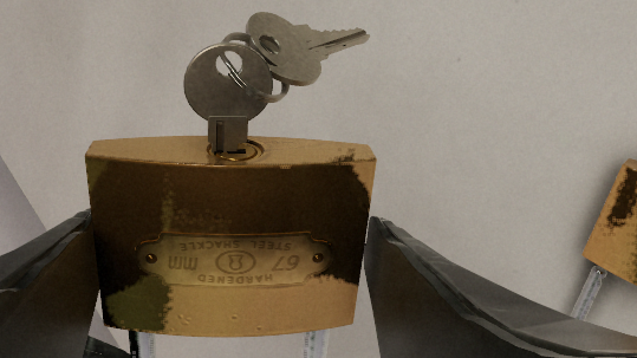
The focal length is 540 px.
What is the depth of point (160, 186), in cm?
12.2
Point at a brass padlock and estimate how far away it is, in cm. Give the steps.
Position in the image: (207, 271)
Opposite edges: (99, 289), (358, 289)
Apparent size = 358 - 99 = 259 px
True size ≈ 6.6 cm
Distance from the camera = focal length · true size / apparent size = 540 · 6.6 / 259 = 13.8 cm
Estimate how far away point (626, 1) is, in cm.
20.3
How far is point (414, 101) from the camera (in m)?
0.276
